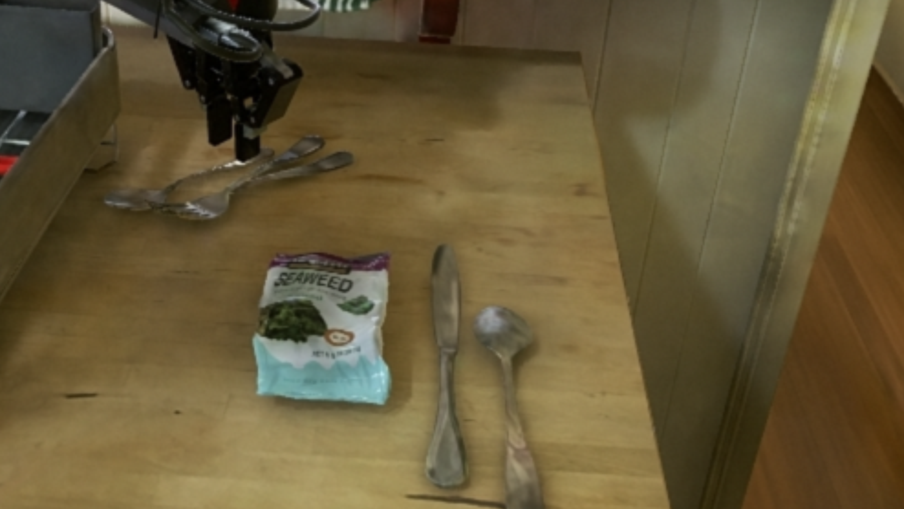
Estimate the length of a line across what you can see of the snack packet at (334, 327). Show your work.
Real size ≈ 8.2 cm
Opposite edges: (256, 327), (380, 327)
Size in the image = 380 - 256 = 124 px
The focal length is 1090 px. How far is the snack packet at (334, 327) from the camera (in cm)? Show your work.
Distance = focal length · real size / size in the image = 1090 · 8.2 / 124 = 72.1 cm
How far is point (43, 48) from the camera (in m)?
0.887
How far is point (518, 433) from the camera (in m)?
0.697
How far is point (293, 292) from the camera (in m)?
0.750
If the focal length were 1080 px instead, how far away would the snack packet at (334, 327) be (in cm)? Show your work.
Distance = focal length · real size / size in the image = 1080 · 8.2 / 124 = 71.4 cm
